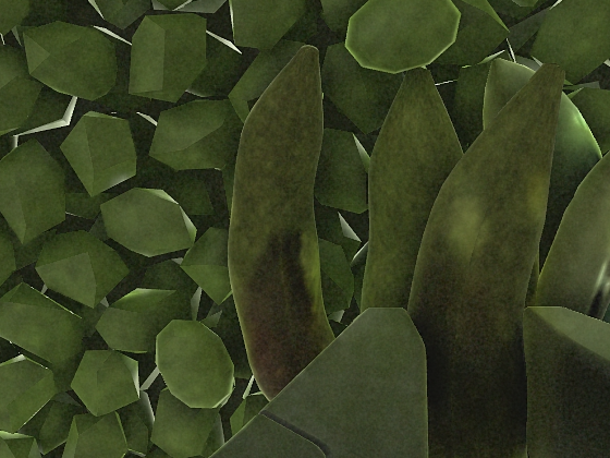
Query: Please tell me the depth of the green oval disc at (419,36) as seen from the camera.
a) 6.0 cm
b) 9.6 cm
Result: b
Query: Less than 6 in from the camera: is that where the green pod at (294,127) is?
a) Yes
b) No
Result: a
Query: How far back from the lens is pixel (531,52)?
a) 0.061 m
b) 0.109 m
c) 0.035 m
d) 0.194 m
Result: b
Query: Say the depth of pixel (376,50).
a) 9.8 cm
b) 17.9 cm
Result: a
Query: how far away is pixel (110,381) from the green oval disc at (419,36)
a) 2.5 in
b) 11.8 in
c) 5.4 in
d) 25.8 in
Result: a
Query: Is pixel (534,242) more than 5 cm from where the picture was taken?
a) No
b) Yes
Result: b
